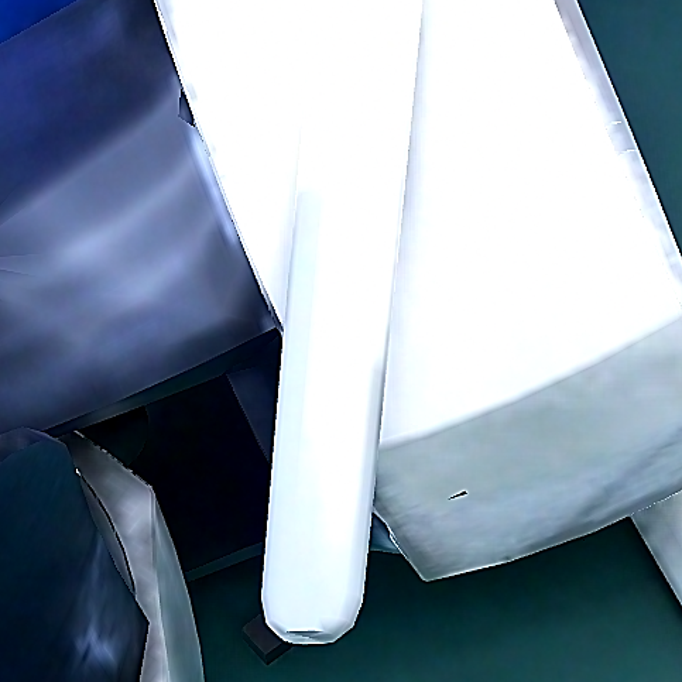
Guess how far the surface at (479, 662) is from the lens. 0.785 metres.
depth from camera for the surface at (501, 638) 0.787 metres.
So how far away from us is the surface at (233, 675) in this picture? 0.787 metres.
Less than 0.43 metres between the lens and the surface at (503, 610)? No.
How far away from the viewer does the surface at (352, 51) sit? 0.697 metres.
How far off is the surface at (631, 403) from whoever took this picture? 0.725 metres.
